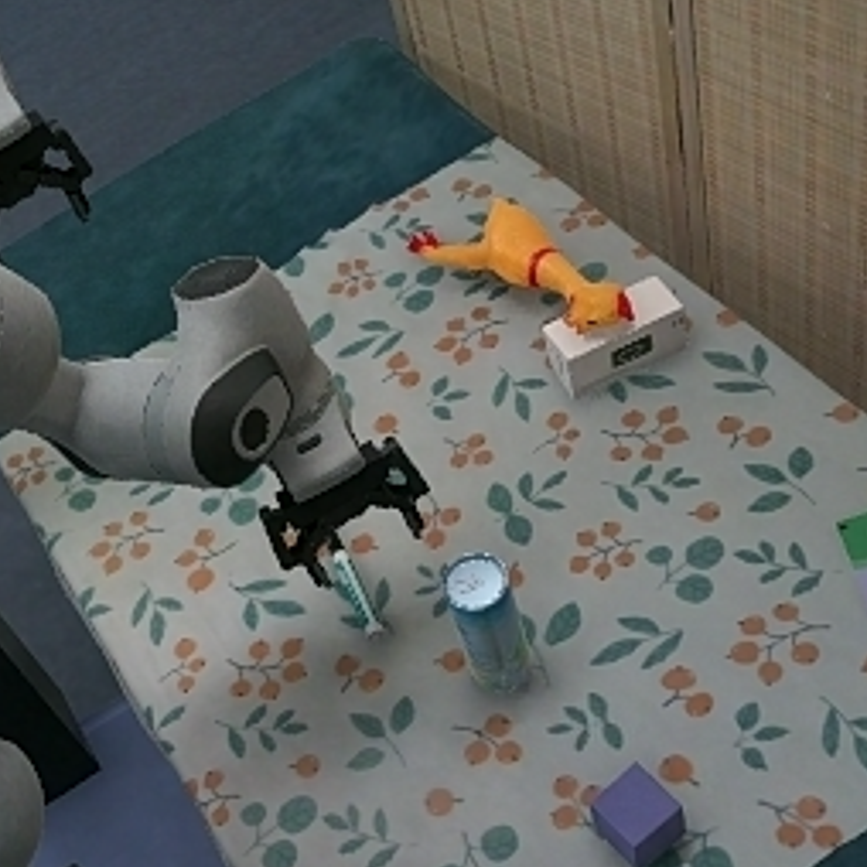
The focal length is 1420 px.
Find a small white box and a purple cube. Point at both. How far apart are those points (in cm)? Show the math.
Small white box: at (663, 322), depth ≈ 141.8 cm
Purple cube: at (650, 807), depth ≈ 111.5 cm
Difference in the image plane ≈ 41.4 cm
Depth difference = 141.8 − 111.5 = 30.3 cm
Total distance = √(difference in the image plane² + depth difference²) = √(41.4² + 30.3²) = 51.3 cm
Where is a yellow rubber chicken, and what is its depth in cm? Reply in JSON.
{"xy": [500, 247], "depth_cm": 152.9}
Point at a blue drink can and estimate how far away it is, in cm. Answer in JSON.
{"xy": [486, 629], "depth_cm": 118.7}
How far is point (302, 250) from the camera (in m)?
1.718
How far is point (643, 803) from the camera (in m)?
1.118
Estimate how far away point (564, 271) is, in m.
1.473
